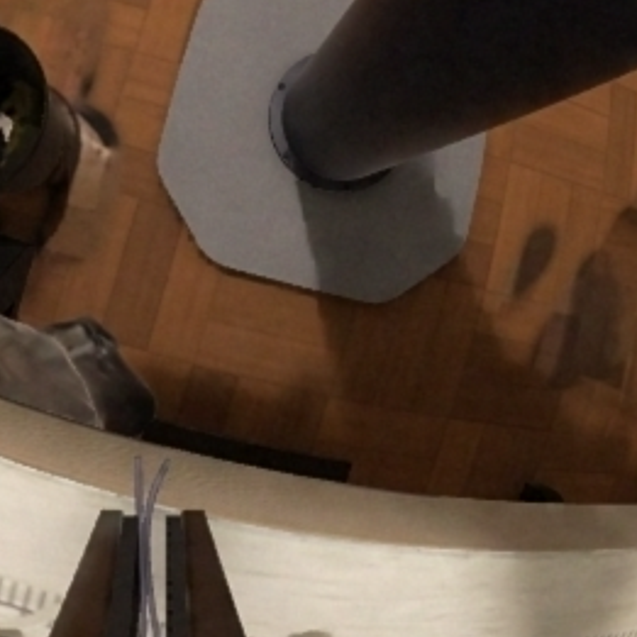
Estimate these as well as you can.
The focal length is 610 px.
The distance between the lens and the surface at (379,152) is 62.3 cm.
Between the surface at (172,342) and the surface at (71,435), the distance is 75.2 cm.
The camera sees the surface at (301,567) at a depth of 12.4 cm.
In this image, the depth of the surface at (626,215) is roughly 104.8 cm.
